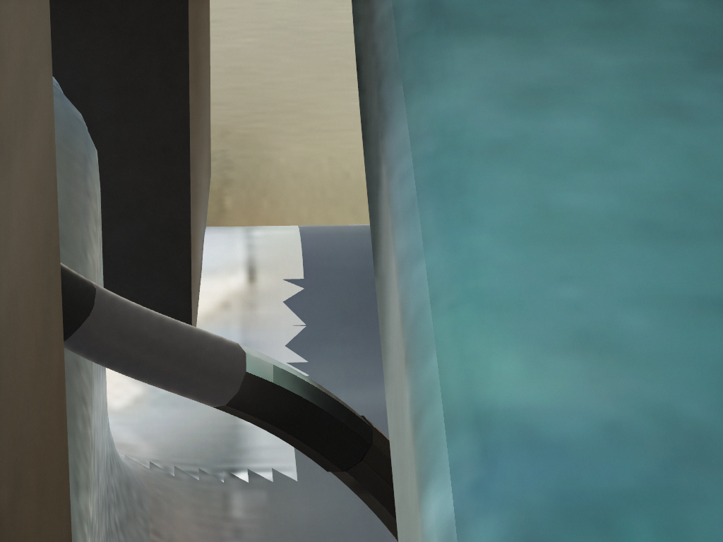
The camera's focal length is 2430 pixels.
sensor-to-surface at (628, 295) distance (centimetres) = 19.7
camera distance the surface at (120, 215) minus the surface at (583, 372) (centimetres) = 59.9
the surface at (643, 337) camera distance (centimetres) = 19.1
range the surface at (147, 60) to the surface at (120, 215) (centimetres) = 5.6
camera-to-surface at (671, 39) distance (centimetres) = 24.1
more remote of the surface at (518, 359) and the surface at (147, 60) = surface at (147, 60)
